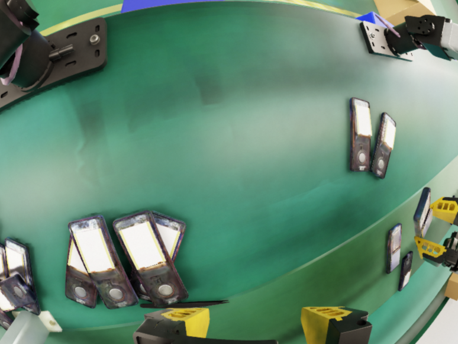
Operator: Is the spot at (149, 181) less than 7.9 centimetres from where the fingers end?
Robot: no
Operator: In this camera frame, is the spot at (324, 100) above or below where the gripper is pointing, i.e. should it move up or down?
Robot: Camera frame says up.
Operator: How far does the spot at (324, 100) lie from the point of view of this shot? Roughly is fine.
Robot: 30 centimetres.
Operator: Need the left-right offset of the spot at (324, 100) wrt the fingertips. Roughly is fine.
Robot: Something like 11 centimetres to the right.
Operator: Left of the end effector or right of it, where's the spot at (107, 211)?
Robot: left
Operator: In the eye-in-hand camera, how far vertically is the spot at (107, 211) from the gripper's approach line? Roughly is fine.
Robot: 8 centimetres up in the tool frame.
